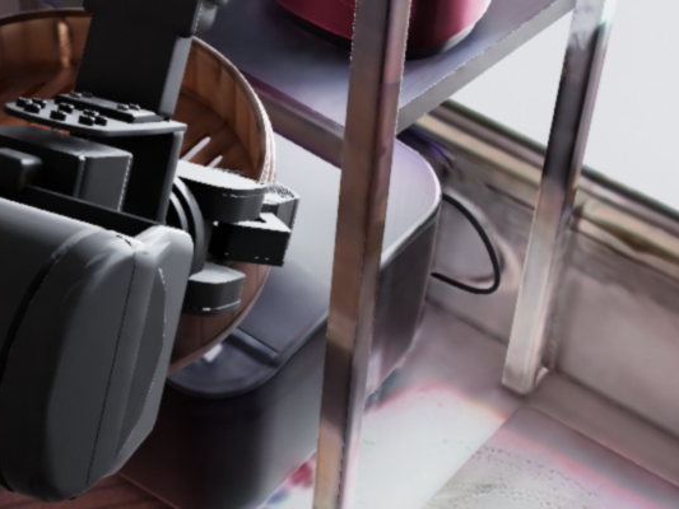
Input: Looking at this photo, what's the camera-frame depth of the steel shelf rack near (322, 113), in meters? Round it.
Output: About 1.1 m.
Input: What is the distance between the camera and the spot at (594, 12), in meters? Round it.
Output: About 1.2 m.
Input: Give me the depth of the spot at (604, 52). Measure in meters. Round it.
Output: About 1.2 m.
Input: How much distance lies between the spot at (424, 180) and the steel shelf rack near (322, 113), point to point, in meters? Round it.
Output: About 0.4 m.
